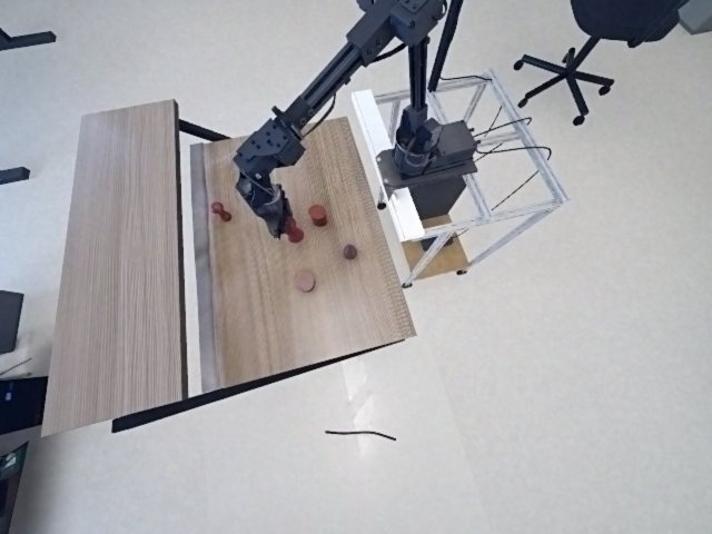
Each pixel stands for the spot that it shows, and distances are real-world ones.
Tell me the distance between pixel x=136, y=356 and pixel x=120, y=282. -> 136mm
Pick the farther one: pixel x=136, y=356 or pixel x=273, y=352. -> pixel x=273, y=352
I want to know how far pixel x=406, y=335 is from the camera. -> 516mm
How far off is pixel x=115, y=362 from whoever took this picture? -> 383mm
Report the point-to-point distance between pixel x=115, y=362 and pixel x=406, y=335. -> 503mm
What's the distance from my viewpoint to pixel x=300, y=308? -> 534mm
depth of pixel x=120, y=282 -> 423mm
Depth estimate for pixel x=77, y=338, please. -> 395mm
